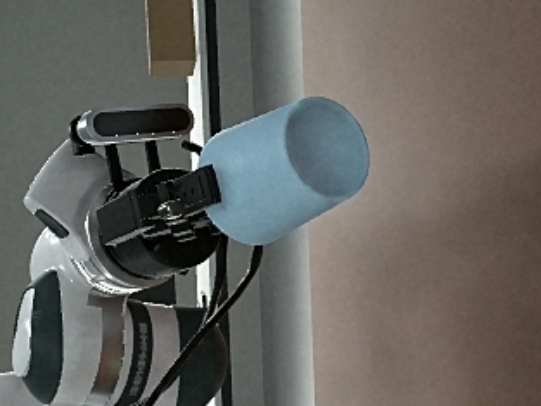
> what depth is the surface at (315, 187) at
Roughly 40.7 cm.
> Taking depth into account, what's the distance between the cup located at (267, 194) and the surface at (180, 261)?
Roughly 15.2 cm.
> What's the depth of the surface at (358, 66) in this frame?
Roughly 101.9 cm.
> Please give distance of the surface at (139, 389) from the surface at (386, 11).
Roughly 51.9 cm.
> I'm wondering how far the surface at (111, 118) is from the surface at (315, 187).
Roughly 21.5 cm.
